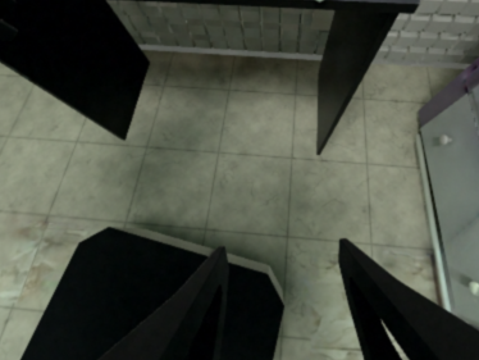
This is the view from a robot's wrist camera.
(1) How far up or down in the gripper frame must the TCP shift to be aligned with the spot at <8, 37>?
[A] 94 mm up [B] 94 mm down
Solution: A
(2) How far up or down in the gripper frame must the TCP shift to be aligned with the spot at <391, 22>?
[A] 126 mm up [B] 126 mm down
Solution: A
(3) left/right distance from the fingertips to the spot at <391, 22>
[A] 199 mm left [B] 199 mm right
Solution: B
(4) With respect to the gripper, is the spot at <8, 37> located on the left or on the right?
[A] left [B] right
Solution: A
